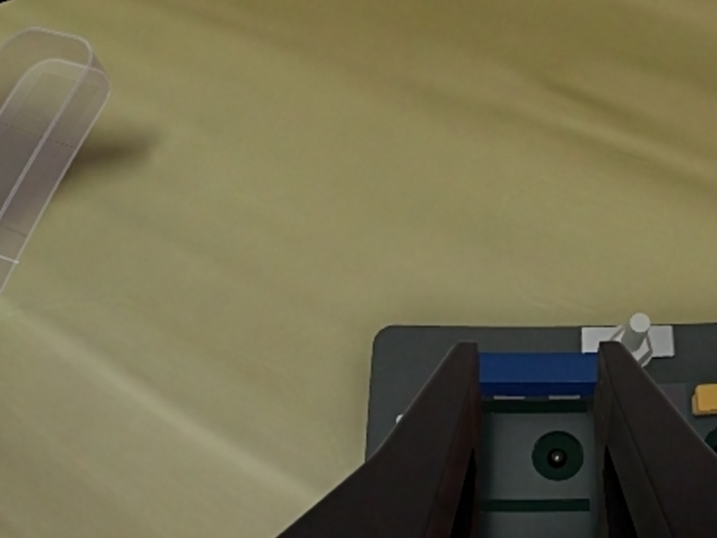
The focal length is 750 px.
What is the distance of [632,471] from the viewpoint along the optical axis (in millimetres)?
71

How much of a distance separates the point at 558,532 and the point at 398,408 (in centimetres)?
4.0

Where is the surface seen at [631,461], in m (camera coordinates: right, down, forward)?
(0.027, 0.020, 0.072)

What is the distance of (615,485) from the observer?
0.091 metres

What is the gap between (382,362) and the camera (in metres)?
0.146

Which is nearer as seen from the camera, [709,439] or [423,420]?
[423,420]

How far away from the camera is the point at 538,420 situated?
0.404ft

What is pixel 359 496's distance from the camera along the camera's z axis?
0.066m

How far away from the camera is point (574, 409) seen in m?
0.126

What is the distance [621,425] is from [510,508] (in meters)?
0.050

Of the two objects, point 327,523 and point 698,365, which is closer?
point 327,523

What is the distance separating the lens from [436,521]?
0.065 m

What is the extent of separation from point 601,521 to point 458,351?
3.0 centimetres

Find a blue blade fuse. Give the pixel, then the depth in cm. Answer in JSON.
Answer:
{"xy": [580, 379], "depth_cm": 10.2}

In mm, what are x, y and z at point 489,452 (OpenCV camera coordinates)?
(21, 31, 123)

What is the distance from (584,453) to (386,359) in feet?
0.143

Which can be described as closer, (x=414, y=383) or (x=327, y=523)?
(x=327, y=523)

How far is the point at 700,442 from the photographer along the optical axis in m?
0.068
